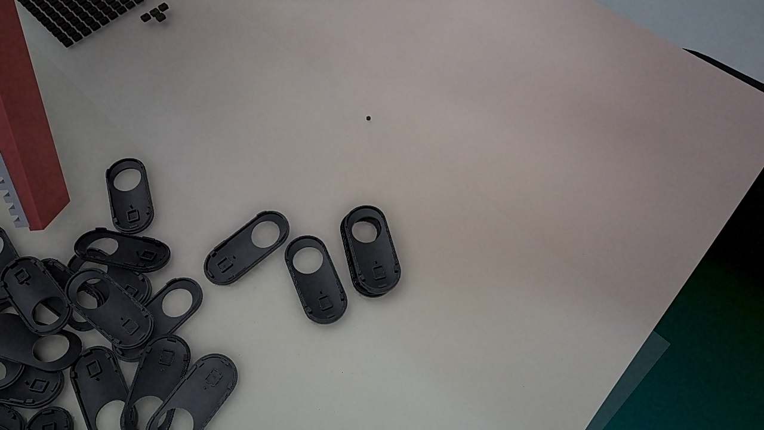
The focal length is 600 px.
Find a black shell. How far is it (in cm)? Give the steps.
Position in the image: (132, 214)
Edge pixels: (109, 199), (150, 193)
Size in the image = √((150 − 109)² + (199 − 193)²) = 41 px
Physical size ≈ 1.4 cm
Distance = focal length × physical size / size in the image = 600 × 1.4 / 41 = 20.5 cm
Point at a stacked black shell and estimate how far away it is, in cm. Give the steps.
Position in the image: (381, 267)
Edge pixels: (351, 255), (393, 243)
Size in the image = √((393 − 351)² + (255 − 243)²) = 44 px
Physical size ≈ 1.4 cm
Distance = focal length × physical size / size in the image = 600 × 1.4 / 44 = 19.1 cm
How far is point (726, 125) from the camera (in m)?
0.23
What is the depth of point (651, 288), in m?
0.20
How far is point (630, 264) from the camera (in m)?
0.20
